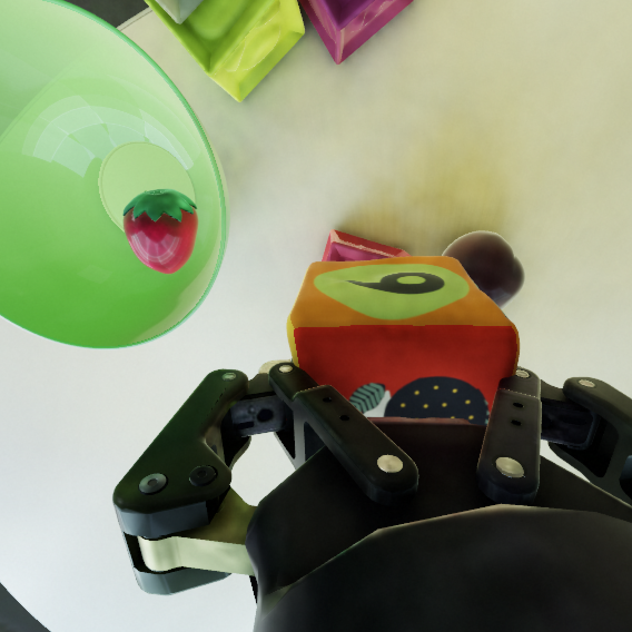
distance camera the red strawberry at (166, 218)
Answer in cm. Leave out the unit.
21.3
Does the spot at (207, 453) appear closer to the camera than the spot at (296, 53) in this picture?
yes
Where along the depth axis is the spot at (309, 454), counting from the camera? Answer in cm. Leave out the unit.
10.4
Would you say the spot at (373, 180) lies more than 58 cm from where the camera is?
no
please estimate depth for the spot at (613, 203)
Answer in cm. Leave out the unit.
23.6
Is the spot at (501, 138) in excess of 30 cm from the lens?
no
